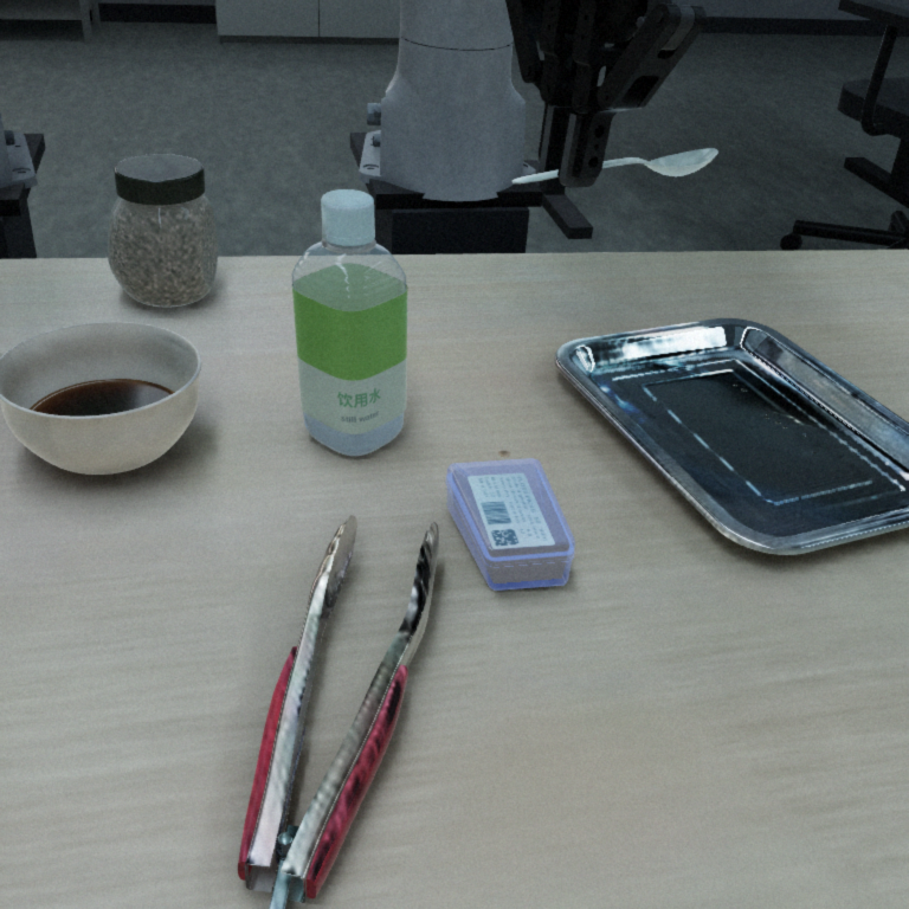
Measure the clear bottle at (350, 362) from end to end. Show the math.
True span ≈ 13.0 cm
Endpoints: (350, 246), (350, 455)
Span in the image = 455 - 246 = 209 px
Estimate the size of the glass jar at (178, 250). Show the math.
True span ≈ 8.4 cm
Endpoints: (107, 252), (217, 249)
Span in the image = √((217 - 107)² + (252 - 249)²) = 110 px
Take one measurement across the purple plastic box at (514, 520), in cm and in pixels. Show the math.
True span ≈ 5.5 cm
Endpoints: (466, 543), (558, 501)
Span in the image = √((558 - 466)² + (543 - 501)²) = 101 px
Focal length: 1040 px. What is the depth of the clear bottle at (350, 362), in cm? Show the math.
Distance = focal length × true span / span in the image = 1040 × 13.0 / 209 = 64.7 cm
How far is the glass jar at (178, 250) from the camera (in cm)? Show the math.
Distance = focal length × true span / span in the image = 1040 × 8.4 / 110 = 79.4 cm
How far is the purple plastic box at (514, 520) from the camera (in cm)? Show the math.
Distance = focal length × true span / span in the image = 1040 × 5.5 / 101 = 56.6 cm
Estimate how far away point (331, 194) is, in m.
0.59
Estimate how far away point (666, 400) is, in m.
0.73
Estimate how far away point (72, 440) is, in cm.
57.4
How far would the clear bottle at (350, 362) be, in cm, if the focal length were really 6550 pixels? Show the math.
Distance = focal length × true span / span in the image = 6550 × 13.0 / 209 = 407.4 cm
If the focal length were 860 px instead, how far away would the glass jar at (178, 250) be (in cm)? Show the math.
Distance = focal length × true span / span in the image = 860 × 8.4 / 110 = 65.7 cm
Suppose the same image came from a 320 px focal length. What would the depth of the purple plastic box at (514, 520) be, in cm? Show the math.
Distance = focal length × true span / span in the image = 320 × 5.5 / 101 = 17.4 cm
